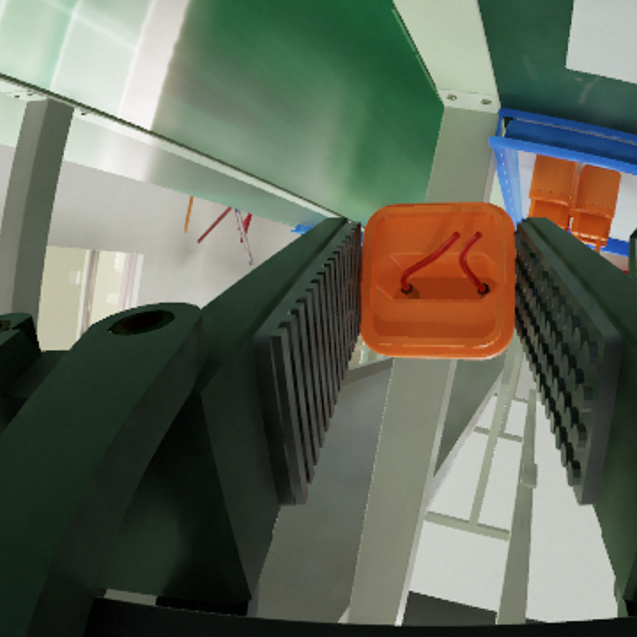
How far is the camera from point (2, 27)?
342 millimetres

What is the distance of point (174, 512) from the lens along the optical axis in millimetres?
49

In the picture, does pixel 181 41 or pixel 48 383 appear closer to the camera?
pixel 48 383

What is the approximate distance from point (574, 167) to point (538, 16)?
19.6 cm

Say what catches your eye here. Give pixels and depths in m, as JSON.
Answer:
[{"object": "blue tray", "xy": [591, 147], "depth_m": 0.340}]

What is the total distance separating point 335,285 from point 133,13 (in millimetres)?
320

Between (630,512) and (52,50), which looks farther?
(52,50)

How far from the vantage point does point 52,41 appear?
0.374 meters

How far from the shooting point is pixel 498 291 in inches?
4.19

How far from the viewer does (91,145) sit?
32.53 inches

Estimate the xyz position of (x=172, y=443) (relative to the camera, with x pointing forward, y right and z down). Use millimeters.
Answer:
(46, -12, 10)

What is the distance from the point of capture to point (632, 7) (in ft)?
0.599

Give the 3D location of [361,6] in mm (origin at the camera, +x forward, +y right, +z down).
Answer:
(269, 16, -165)

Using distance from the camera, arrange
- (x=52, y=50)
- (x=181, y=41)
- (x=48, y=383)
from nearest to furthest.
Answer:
(x=48, y=383), (x=181, y=41), (x=52, y=50)

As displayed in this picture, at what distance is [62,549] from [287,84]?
0.451 metres

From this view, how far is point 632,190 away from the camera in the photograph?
43.4cm

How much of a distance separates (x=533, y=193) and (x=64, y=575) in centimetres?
43.7

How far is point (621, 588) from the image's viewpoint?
0.149ft
